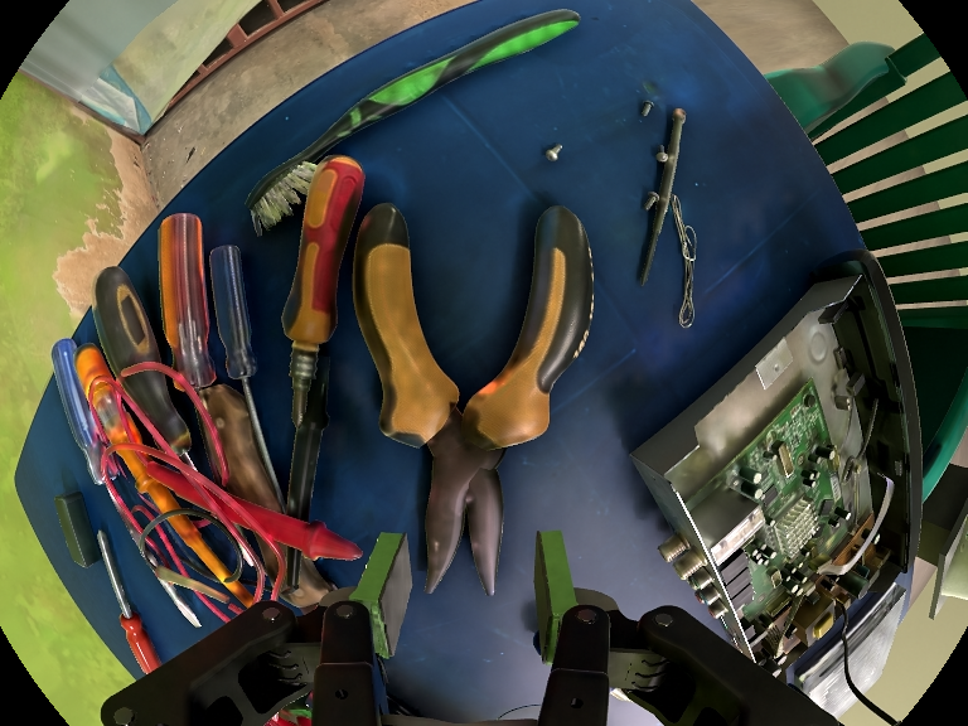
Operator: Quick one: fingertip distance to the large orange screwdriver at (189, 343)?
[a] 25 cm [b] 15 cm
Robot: b
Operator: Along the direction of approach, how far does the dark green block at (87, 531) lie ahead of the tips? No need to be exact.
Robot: 2 cm.
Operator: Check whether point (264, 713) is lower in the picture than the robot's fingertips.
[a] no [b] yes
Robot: b
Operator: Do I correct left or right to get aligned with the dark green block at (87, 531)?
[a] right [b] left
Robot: b
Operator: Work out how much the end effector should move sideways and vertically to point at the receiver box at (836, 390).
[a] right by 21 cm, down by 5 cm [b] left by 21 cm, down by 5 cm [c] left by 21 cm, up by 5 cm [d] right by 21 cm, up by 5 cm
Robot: d
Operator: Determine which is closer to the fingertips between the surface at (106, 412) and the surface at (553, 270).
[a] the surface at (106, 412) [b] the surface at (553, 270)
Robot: b
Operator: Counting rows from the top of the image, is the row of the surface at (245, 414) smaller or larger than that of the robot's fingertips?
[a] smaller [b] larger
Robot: a
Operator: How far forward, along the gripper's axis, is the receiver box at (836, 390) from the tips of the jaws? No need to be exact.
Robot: 4 cm.
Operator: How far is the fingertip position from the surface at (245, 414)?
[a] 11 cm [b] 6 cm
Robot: a
